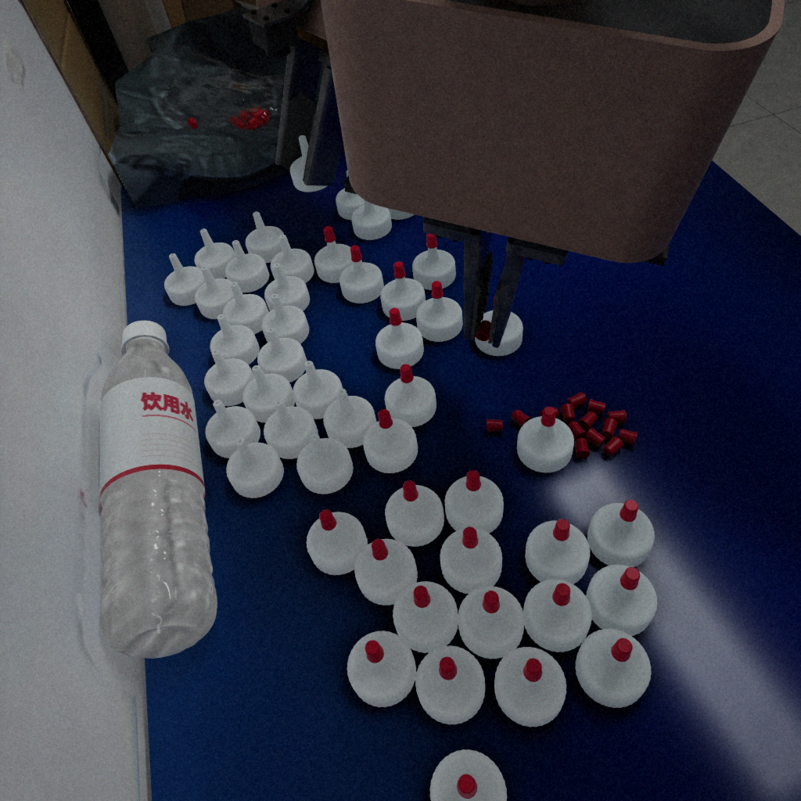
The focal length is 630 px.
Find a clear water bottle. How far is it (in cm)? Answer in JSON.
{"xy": [160, 585], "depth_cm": 30.1}
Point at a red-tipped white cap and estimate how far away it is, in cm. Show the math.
Pixel: (400, 444)
Endpoints: (364, 451), (416, 440)
Span in pixels = sqrt((416 - 364)**2 + (451 - 440)**2) = 53 px
Actual span ~ 3.2 cm
Depth = focal length * actual span / span in pixels = 630 * 3.2 / 53 = 38.0 cm
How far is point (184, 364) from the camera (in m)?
0.465
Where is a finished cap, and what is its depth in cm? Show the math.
Pixel: (407, 346)
Endpoints: (376, 350), (423, 341)
Span in pixels = sqrt((423 - 376)**2 + (350 - 341)**2) = 48 px
Actual span ~ 3.3 cm
Depth = focal length * actual span / span in pixels = 630 * 3.3 / 48 = 43.3 cm
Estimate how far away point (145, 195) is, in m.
0.588
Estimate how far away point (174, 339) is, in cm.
48.2
